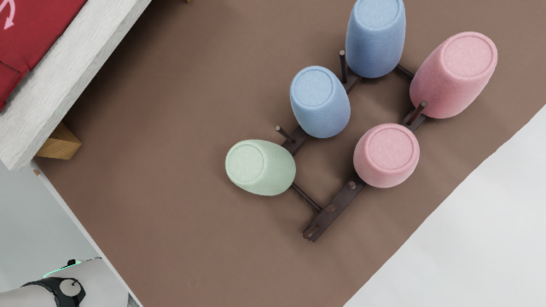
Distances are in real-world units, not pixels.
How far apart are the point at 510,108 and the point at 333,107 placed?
0.832ft

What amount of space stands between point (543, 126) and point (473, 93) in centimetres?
15.5

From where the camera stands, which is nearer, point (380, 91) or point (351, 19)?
point (351, 19)

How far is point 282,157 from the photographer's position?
400 millimetres

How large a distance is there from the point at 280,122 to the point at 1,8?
517mm

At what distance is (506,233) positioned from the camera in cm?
40.0

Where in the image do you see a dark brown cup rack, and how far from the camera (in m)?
(330, 208), 0.342 m

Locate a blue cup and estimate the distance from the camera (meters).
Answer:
(311,86), 0.353 meters

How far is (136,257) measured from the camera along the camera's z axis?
0.532m

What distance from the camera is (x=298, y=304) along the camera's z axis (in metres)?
0.454

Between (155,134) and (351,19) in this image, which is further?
(155,134)

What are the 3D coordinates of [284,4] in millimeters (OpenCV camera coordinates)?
(19, -248, 518)

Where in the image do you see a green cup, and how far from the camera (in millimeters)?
(272, 170), 366 millimeters

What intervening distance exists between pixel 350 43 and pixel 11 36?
55.0 centimetres

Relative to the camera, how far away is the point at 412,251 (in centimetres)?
42.6

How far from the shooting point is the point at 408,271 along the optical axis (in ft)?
1.391

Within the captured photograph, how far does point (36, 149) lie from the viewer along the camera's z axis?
500 millimetres

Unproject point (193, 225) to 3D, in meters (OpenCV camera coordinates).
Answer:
(-0.131, 0.119, 0.512)

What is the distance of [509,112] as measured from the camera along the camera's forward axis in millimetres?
414
